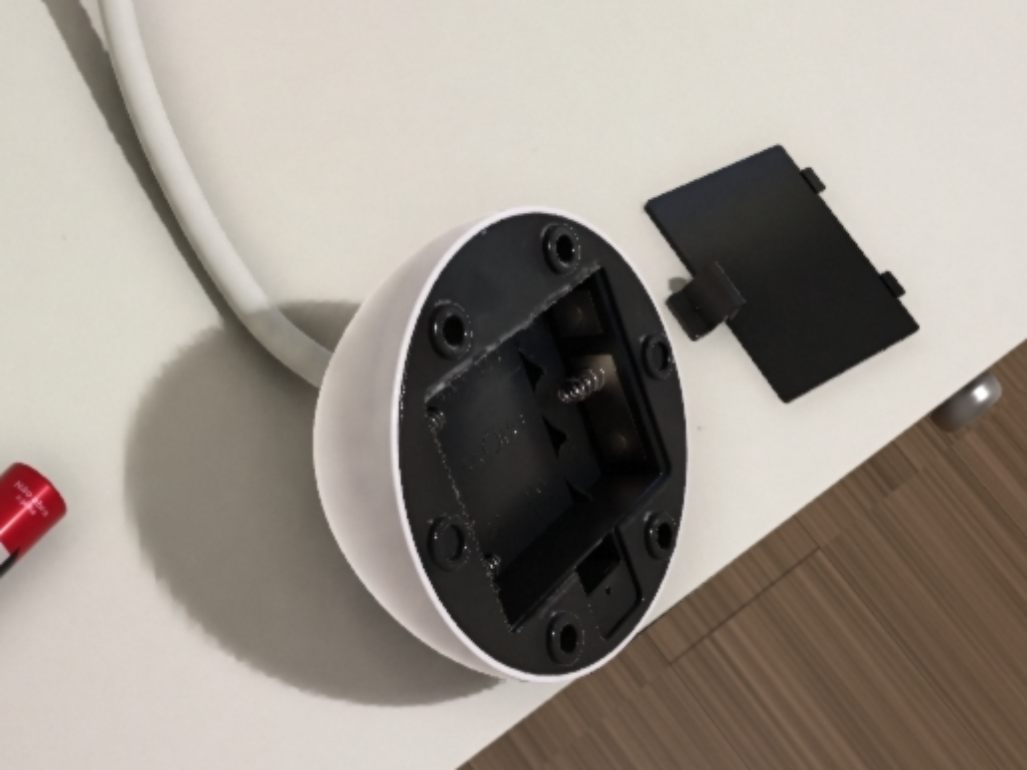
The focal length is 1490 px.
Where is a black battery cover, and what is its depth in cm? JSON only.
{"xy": [818, 280], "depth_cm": 36.9}
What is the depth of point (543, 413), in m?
0.297
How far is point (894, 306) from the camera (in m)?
0.372
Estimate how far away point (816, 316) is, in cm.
36.4
